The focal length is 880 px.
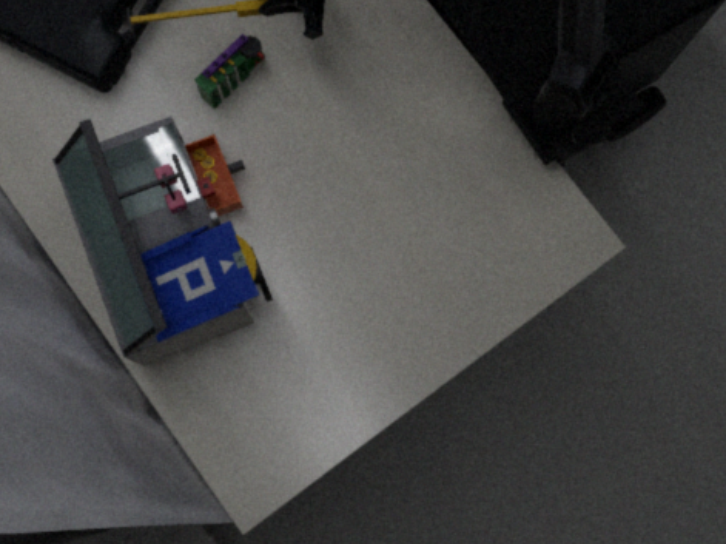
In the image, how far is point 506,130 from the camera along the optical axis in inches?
53.32

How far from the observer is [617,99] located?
135.2 cm

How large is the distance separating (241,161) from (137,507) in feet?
2.03

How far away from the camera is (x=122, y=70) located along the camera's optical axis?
1.34 meters

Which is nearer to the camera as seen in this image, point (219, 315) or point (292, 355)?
point (219, 315)

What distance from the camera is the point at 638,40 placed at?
163.3cm

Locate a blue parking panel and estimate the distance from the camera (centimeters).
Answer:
(191, 276), 114.5 centimeters

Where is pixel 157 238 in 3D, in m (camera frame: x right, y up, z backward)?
(-0.274, 0.045, -1.175)

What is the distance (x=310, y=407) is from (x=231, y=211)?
0.31 m

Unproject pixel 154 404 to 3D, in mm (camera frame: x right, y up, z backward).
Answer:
(-298, -190, -1254)

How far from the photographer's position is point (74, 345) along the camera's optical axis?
3.407 feet

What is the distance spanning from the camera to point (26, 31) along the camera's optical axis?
4.266ft

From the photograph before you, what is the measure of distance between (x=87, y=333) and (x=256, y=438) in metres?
0.28

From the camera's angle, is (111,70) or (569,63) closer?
(569,63)

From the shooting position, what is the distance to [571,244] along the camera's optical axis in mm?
1321

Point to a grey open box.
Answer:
[105, 210]

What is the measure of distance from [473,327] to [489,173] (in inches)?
9.40

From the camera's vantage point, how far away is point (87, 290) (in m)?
1.28
